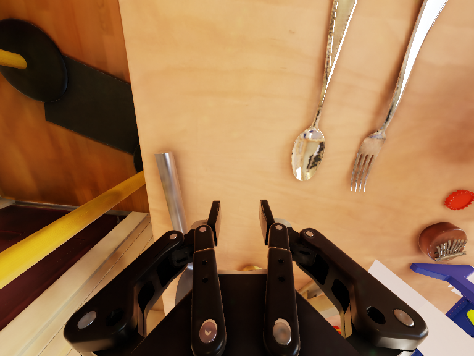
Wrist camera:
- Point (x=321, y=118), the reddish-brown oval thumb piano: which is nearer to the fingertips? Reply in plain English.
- Closer one's point (x=321, y=118).
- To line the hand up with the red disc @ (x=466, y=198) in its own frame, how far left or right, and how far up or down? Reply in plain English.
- It's 322 millimetres to the right and 25 millimetres down.
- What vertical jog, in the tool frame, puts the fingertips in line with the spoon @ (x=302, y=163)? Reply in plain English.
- Move 24 millimetres up.
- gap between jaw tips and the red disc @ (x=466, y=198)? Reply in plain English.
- 329 millimetres from the fingertips.
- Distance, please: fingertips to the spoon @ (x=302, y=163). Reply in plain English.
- Roughly 111 millimetres.
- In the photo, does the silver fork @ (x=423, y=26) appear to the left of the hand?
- No.
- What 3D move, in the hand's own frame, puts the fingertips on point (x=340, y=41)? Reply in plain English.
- The TCP reaches point (x=340, y=41) after a tool-frame translation of 101 millimetres to the right, 152 millimetres up and 65 millimetres forward.
